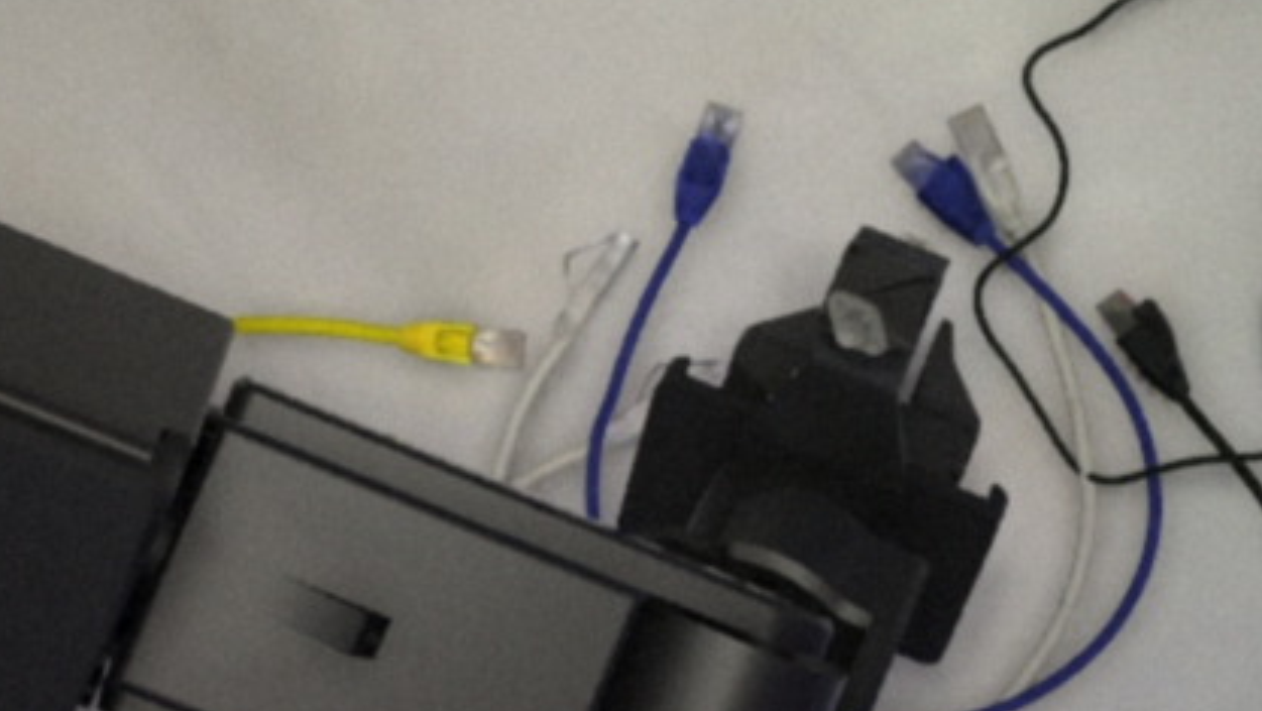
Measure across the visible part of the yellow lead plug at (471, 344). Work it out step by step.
Actual size ≈ 4.0 cm
Edges: (400, 337), (523, 349)
Size in the image = √((523 − 400)² + (349 − 337)²) = 124 px
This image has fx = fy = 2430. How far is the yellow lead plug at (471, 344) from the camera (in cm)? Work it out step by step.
Depth = focal length × actual size / size in the image = 2430 × 4.0 / 124 = 78.4 cm
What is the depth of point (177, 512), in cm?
51.9
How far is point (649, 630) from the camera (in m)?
0.549
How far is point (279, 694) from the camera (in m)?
0.520
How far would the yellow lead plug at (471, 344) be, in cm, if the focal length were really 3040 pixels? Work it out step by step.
Depth = focal length × actual size / size in the image = 3040 × 4.0 / 124 = 98.1 cm
